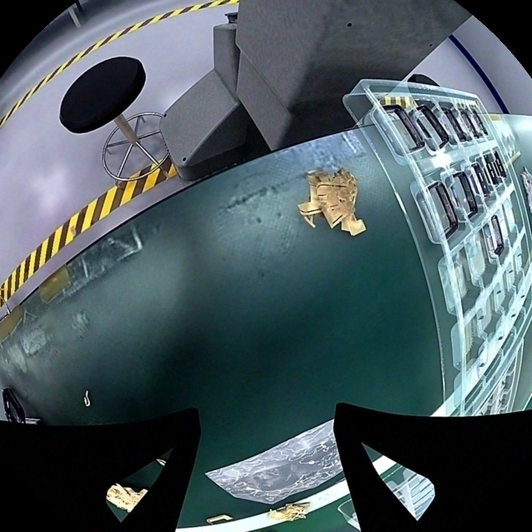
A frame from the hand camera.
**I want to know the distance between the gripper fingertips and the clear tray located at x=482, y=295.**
23.7 centimeters.

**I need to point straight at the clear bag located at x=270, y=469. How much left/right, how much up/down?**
0.4 centimeters right, 11.0 centimeters down.

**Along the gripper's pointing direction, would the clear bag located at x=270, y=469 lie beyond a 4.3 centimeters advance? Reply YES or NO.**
YES.

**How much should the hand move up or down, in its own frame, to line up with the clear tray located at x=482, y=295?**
3.6 centimeters up.

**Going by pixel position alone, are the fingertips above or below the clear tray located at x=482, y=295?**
Below.

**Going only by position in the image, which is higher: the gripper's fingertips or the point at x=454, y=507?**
The gripper's fingertips.

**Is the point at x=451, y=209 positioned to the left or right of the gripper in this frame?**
Right.

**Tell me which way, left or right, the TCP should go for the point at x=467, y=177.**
Right.

